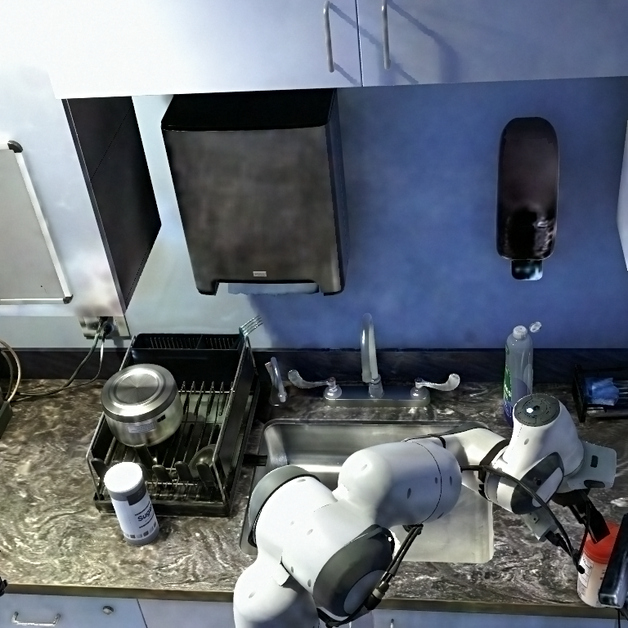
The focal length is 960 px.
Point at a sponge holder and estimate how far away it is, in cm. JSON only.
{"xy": [580, 418], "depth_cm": 214.6}
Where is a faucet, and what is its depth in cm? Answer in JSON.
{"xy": [409, 398], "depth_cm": 224.6}
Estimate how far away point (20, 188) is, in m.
1.700
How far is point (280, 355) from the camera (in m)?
2.312
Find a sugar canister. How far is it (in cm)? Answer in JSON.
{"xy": [145, 531], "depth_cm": 199.8}
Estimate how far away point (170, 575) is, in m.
1.953
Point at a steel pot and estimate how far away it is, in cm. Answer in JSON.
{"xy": [132, 392], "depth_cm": 205.0}
